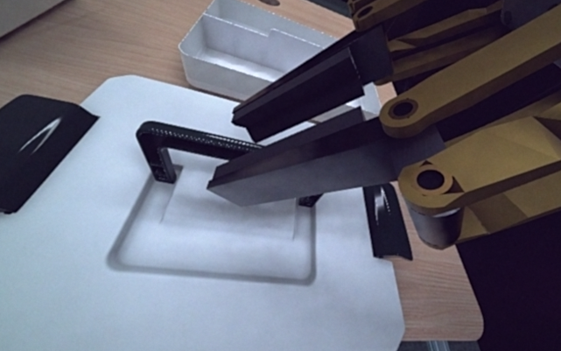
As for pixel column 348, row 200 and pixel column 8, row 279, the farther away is pixel column 348, row 200.
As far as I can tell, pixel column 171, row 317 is 97 millimeters from the camera.
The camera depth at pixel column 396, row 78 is 85 millimeters.
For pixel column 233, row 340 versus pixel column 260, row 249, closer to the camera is pixel column 233, row 340.
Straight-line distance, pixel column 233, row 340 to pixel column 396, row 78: 144 millimeters.
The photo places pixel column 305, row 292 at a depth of 113 millimeters.
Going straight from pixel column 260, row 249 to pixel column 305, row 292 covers 36 millimeters.
